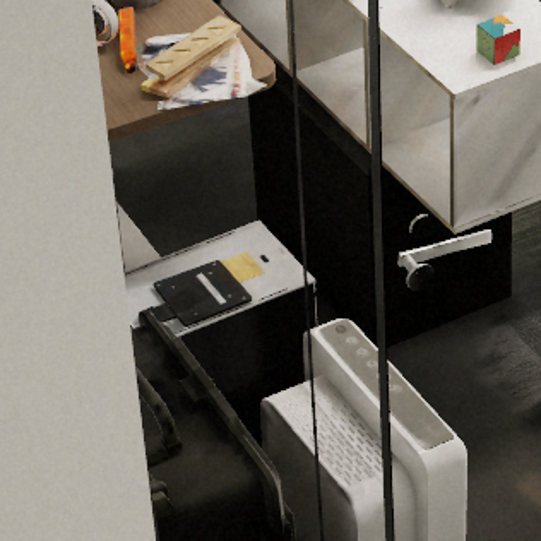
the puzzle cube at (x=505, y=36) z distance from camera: 4.32 m
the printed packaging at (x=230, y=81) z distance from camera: 4.47 m
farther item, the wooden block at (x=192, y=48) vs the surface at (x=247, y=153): The surface at (x=247, y=153)
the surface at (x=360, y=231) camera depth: 4.80 m
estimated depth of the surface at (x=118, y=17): 4.63 m
